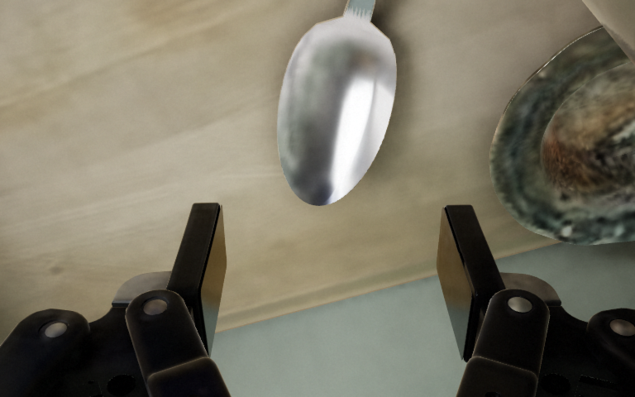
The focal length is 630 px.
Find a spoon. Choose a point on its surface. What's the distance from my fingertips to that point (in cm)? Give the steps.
Where the fingertips would meet: pixel (331, 224), depth ≈ 17.5 cm
Spoon: pixel (337, 132), depth ≈ 22.1 cm
Ahead = object depth − fingertip depth = 22.1 − 17.5 = 4.6 cm
Right of the fingertips ≈ 0.3 cm
Down from the fingertips ≈ -3.0 cm
Total distance = √(ahead² + right² + down²) = √(4.6² + 0.3² + (-3.0)²) = 5.5 cm
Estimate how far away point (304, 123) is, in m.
0.218
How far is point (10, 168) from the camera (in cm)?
24.4
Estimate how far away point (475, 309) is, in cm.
13.6
